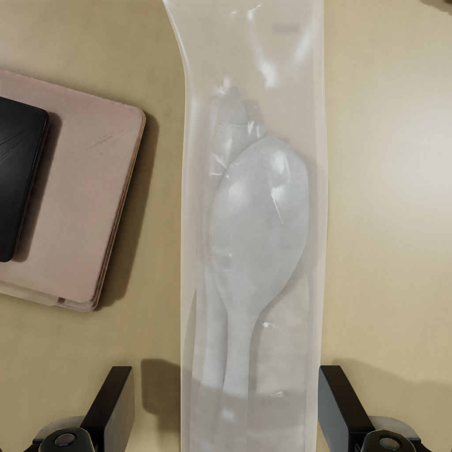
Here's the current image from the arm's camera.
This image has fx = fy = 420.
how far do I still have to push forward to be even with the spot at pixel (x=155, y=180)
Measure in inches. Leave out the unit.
0.2

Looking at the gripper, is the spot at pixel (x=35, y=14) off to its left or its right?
left

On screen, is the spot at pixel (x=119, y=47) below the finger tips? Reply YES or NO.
NO.

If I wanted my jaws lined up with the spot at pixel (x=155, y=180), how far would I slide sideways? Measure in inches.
1.0 left

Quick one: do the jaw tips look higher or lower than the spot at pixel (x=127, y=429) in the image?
Higher.

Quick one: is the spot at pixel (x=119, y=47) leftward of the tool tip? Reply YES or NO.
YES.

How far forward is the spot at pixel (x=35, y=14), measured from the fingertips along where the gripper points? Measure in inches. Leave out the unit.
0.2

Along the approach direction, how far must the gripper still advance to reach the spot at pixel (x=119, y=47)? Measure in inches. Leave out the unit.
0.2

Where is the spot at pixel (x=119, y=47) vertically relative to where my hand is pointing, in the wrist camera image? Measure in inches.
4.6 up

